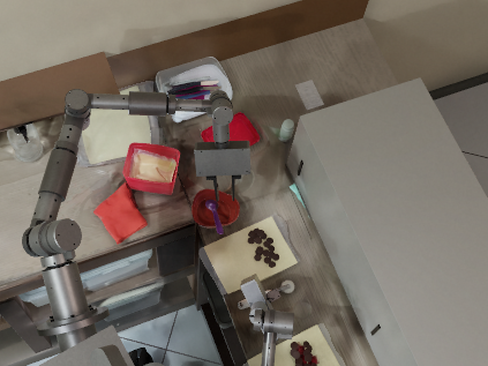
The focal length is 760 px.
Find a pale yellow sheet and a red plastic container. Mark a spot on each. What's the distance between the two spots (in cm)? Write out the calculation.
Pale yellow sheet: pixel (224, 268), depth ≈ 223.6 cm
Red plastic container: pixel (142, 185), depth ≈ 227.3 cm
Gap across the image ≈ 34.7 cm
Depth gap = 227.3 - 223.6 = 3.7 cm
Straight-line distance = √(gap across the image² + depth gap²) = √(34.7² + 3.7²) = 34.9 cm
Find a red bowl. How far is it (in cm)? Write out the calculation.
Pixel: (204, 214)
Opposite edges: (203, 189), (203, 227)
Size in the image = 227 - 189 = 38 px
Actual size ≈ 11.3 cm
Depth = focal length × actual size / size in the image = 760 × 11.3 / 38 = 226.0 cm
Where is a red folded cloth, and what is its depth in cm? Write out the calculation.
Pixel: (115, 213)
Opposite edges: (109, 196), (135, 232)
Size in the image = √((135 - 109)² + (232 - 196)²) = 44 px
Actual size ≈ 13.2 cm
Depth = focal length × actual size / size in the image = 760 × 13.2 / 44 = 228.0 cm
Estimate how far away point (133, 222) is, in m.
2.260
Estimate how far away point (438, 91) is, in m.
3.491
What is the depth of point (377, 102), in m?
2.135
